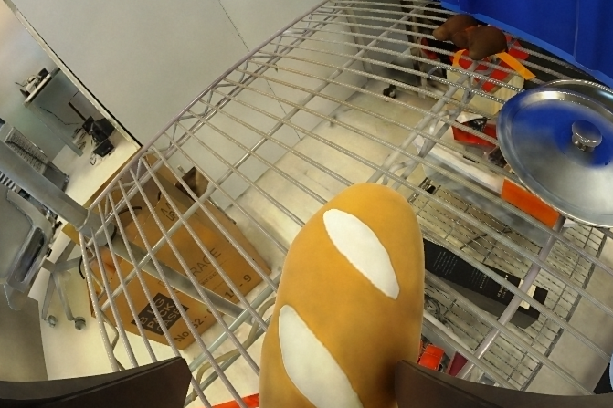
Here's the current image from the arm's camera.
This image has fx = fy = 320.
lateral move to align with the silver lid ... 144 mm right
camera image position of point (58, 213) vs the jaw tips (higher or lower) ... higher
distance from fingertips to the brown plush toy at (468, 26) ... 288 mm
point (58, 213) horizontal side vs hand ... left
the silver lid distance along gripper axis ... 49 mm
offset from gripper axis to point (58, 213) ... 273 mm left, 37 mm down
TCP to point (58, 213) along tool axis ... 191 mm
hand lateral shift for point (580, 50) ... 214 mm right
